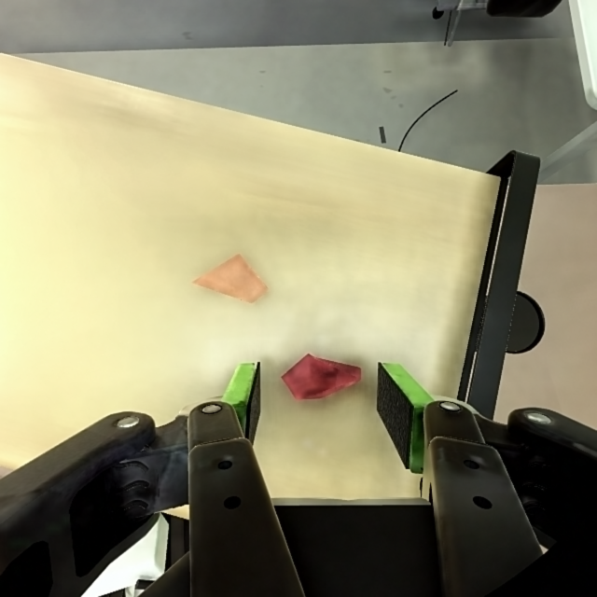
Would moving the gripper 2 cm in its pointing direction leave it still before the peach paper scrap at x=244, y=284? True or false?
True
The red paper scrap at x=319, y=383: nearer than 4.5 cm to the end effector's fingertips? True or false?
True
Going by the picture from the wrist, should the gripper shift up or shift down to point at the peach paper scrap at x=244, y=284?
Up
